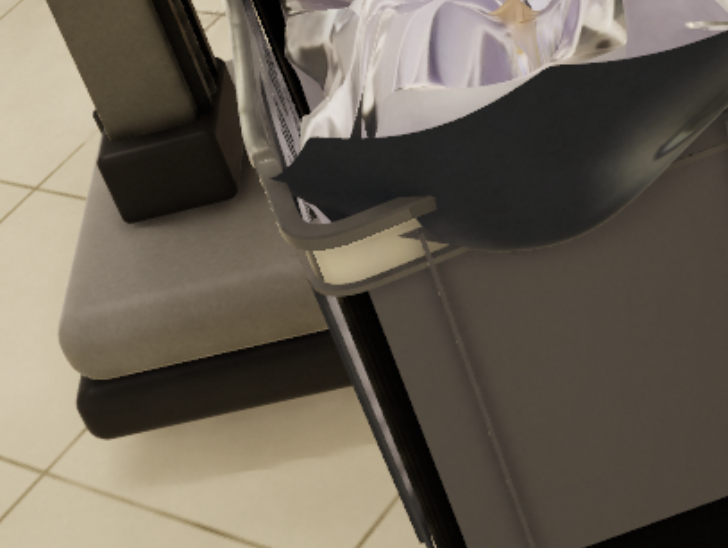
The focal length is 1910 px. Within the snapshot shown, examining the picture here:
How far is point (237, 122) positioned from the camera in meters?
2.04

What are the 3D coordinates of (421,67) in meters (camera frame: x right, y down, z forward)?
(0.035, -0.126, 1.170)

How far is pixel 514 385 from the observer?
45.73 inches

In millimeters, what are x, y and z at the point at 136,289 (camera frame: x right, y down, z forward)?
(-226, 15, 1905)

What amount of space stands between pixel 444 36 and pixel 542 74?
0.17 m

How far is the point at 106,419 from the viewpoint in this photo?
194.6 cm

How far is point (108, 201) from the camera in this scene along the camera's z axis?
2049 millimetres

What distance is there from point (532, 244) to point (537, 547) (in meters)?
0.25

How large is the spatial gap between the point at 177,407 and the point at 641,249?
2.942 feet

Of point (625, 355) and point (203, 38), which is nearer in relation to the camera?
point (625, 355)

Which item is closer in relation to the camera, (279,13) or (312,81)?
(312,81)

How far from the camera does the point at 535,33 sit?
1214 millimetres

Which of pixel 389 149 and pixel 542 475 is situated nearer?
pixel 389 149

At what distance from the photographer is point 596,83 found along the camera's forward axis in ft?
3.39

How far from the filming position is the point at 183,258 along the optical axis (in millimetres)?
1922

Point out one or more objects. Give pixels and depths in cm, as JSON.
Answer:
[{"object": "dark navy fabric", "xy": [569, 144], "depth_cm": 104.1}]

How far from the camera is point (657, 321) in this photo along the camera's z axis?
3.786 ft

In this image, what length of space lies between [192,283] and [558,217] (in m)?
0.87
